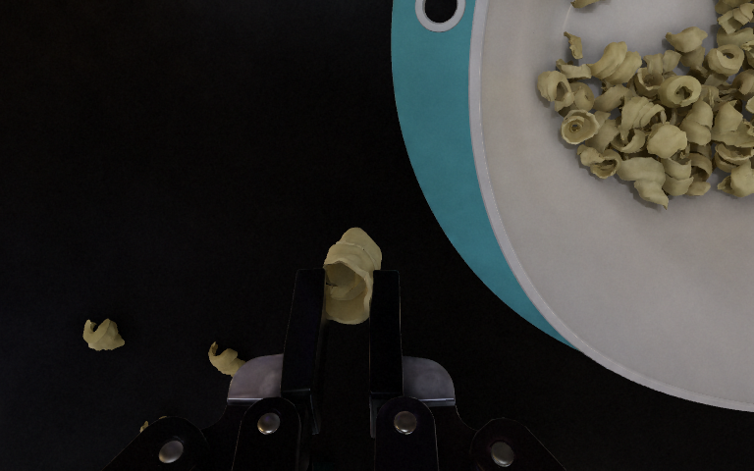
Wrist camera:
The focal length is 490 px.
how far r the fingers from the pasta at (671, 135) Answer: 23.0 centimetres
